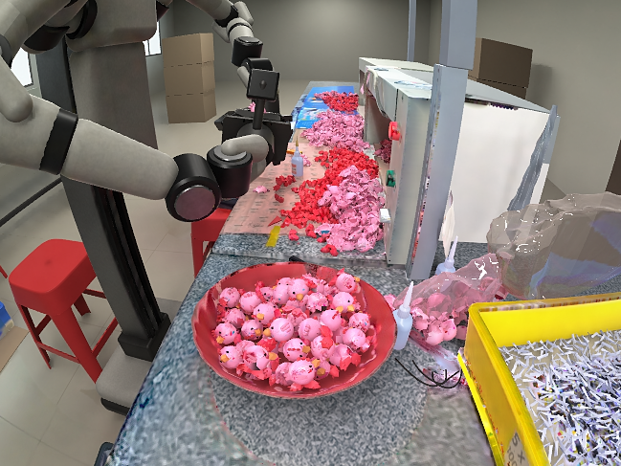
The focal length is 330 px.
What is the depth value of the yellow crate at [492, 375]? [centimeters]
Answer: 30.3
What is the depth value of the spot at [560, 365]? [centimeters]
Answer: 34.9
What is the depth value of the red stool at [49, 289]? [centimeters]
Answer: 80.5
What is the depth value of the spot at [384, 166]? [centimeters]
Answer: 92.5
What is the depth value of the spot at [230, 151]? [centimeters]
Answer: 37.7
